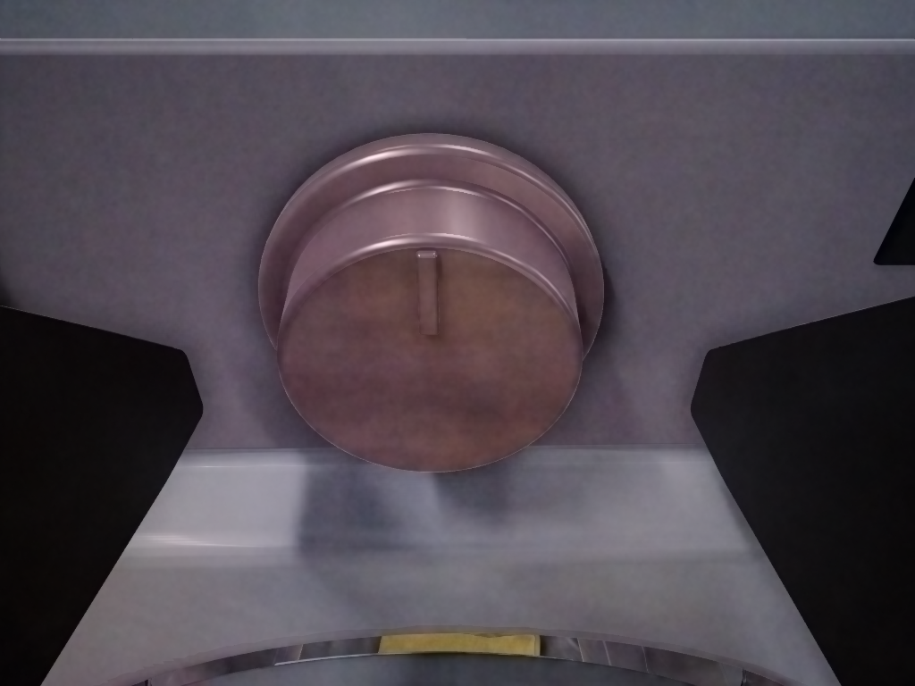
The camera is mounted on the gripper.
Q: Does the width of the washing machine dial exceed 10 cm? (Y/N)
A: N
